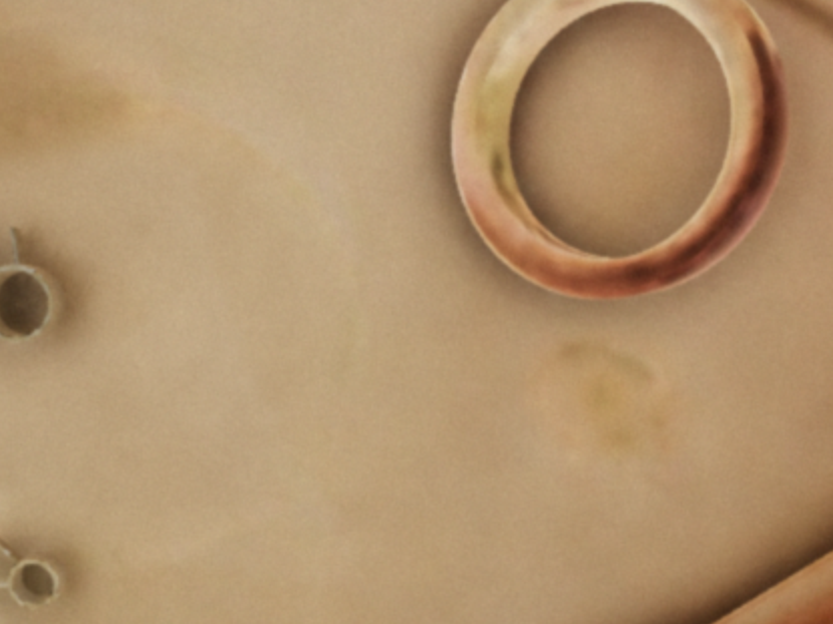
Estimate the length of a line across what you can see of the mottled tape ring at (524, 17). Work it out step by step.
Actual size ≈ 5.7 cm
Edge pixels: (452, 134), (788, 134)
Size in pixels = 788 - 452 = 336 px
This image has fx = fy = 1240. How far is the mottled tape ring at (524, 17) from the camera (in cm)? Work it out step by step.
Distance from the camera = focal length * actual size / size in pixels = 1240 * 5.7 / 336 = 21.0 cm
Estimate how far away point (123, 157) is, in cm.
23.5
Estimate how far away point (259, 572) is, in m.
0.245
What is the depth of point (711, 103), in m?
0.232
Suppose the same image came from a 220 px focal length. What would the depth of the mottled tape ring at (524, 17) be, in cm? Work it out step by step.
Distance from the camera = focal length * actual size / size in pixels = 220 * 5.7 / 336 = 3.7 cm
